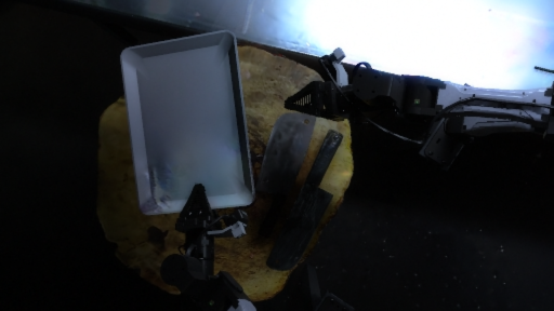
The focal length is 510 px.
[request] Out of the metal tray seen at (189, 113) and the steel cleaver seen at (280, 146), which is closer in? Tell me briefly.
[reply] The closer one is the metal tray.
[request] Ranking the spot at (173, 166) and the dark grey cleaver seen at (307, 208) by distance from the camera, which comes out farther? Tell me briefly.
[reply] The dark grey cleaver seen at (307, 208), it's more distant.
[request] Work out how far the spot at (261, 41) is from the camera's viewpoint. Give it in m. Tell me briefly.
[reply] It's about 1.30 m away.
